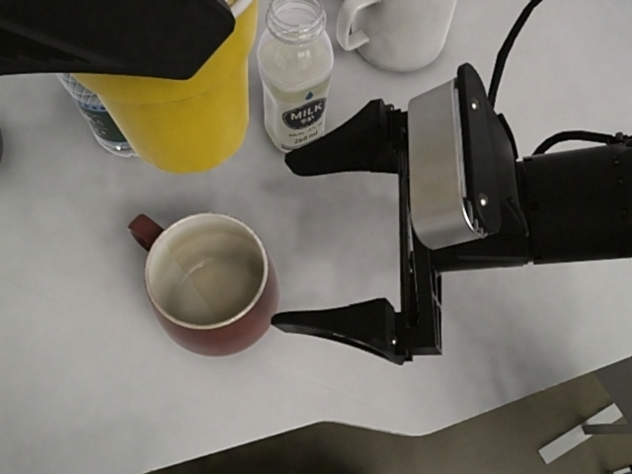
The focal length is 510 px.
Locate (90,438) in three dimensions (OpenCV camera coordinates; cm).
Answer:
(-16.2, 14.5, 36.4)

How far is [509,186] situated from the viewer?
222 millimetres

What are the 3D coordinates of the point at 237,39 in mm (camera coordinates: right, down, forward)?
(-22, -55, 142)

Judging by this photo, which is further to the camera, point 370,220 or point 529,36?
point 529,36

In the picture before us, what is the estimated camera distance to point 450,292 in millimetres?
420

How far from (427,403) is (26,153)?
398mm

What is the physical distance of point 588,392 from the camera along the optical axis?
3.730ft

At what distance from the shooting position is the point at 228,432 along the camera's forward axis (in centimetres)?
37.1

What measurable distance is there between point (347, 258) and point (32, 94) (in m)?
0.327

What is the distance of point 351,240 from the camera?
432 mm

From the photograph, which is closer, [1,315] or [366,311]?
[366,311]

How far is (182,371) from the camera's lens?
38.5 centimetres

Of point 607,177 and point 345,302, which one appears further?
point 345,302

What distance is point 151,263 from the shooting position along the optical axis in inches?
13.12

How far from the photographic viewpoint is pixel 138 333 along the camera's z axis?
394 mm

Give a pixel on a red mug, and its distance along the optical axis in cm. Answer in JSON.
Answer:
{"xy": [222, 305], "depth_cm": 40.0}

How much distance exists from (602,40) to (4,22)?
0.589 m

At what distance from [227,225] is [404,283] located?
143mm
